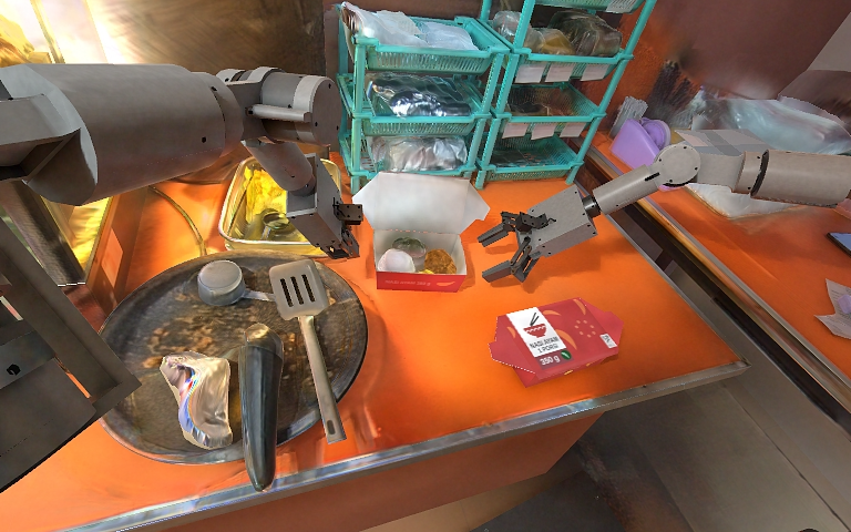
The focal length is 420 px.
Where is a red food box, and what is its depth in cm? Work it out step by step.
Location: (541, 338)
Endpoints: (548, 303), (566, 374)
Apparent size = sqrt((566 - 548)**2 + (374 - 303)**2) = 73 px
True size ~ 12.0 cm
Distance = focal length * true size / apparent size = 420 * 12.0 / 73 = 69.0 cm
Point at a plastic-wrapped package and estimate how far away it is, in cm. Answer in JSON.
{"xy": [387, 101], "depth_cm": 85.3}
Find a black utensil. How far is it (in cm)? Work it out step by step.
Location: (262, 410)
Endpoints: (240, 407), (278, 407)
Apparent size = 278 - 240 = 38 px
True size ~ 4.1 cm
Distance = focal length * true size / apparent size = 420 * 4.1 / 38 = 45.3 cm
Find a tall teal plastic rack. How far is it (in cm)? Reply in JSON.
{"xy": [500, 123], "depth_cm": 94.4}
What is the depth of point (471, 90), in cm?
100.3
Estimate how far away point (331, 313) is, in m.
0.66
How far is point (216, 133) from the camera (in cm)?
28.4
